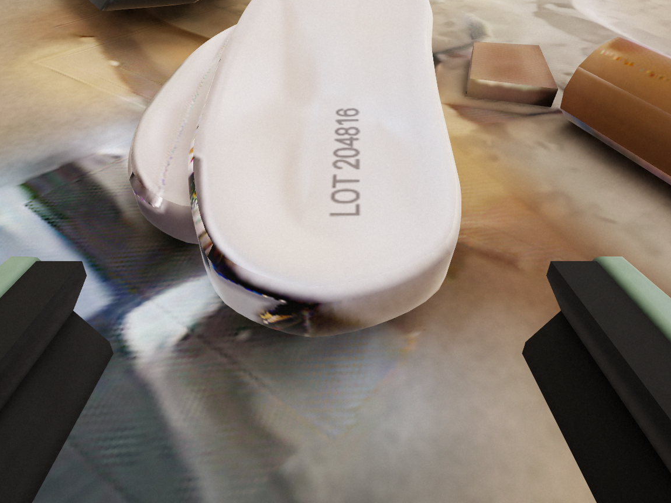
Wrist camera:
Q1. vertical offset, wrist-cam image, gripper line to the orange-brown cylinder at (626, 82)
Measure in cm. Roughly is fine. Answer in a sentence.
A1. The vertical component of the orange-brown cylinder's offset from the gripper axis, in the wrist image, is 1 centimetre up.

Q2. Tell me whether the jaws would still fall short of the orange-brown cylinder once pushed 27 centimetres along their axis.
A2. no

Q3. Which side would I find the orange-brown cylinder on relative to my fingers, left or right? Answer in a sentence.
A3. In the photo, the orange-brown cylinder is found to the right of the gripper.

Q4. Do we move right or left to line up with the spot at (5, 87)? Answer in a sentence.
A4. Horizontally, the spot at (5, 87) is offset from the gripper to the left.

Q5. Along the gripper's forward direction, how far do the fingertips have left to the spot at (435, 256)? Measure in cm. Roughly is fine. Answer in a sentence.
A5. The remaining forward travel before the fingers are even with the spot at (435, 256) is 1 centimetre.

